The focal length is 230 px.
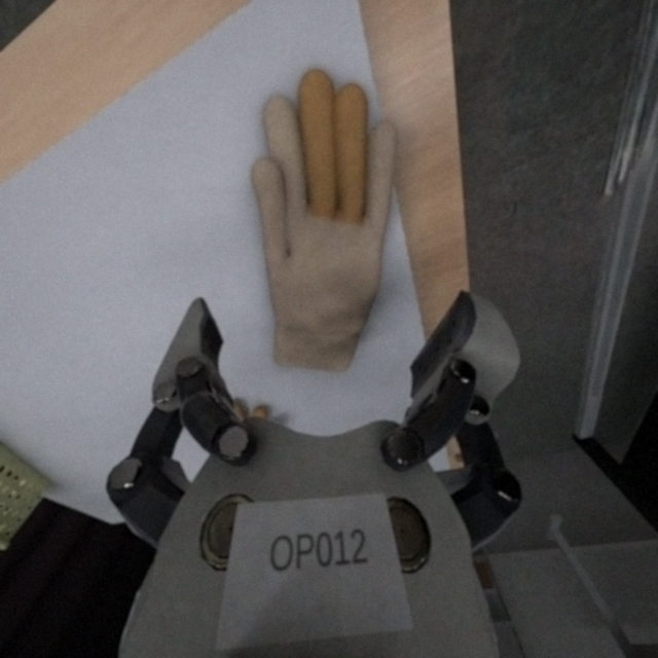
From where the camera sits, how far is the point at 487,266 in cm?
80.6

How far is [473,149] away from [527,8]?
24.2cm

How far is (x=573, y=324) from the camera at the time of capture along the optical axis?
0.928 m

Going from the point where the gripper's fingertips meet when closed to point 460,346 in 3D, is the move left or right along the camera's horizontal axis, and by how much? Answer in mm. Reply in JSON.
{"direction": "right", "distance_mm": 47}

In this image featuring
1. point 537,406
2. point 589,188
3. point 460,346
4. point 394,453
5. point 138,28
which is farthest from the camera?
point 537,406

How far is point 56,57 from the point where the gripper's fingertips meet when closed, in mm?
207

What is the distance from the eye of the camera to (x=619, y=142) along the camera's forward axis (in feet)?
2.021

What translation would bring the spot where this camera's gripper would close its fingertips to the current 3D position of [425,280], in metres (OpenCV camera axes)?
(0.088, -0.024, 0.078)

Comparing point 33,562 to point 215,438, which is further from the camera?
point 33,562

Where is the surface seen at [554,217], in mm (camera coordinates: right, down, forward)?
(701, -346, 717)

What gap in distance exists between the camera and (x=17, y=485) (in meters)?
0.346

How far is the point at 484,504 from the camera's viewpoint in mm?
62

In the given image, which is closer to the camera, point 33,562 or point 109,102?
point 109,102

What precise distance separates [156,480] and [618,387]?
5.925 feet

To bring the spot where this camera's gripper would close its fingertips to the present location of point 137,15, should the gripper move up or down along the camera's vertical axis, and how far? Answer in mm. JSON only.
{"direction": "up", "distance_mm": 149}

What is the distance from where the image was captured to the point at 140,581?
104.1 centimetres

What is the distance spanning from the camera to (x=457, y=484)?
73 mm

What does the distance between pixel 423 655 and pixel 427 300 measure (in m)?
0.210

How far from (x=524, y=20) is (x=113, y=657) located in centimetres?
235.1

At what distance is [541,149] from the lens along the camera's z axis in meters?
0.627

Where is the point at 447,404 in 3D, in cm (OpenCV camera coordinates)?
(3.3, 2.1, 6.5)

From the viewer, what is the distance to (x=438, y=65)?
13.3 centimetres

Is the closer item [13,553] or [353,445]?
[353,445]

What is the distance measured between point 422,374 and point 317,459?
0.076 m

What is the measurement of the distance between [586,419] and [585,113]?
4.506 feet

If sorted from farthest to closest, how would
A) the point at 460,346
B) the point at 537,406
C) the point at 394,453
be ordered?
1. the point at 537,406
2. the point at 460,346
3. the point at 394,453

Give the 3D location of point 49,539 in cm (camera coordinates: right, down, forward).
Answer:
(-103.7, 78.1, 85.8)
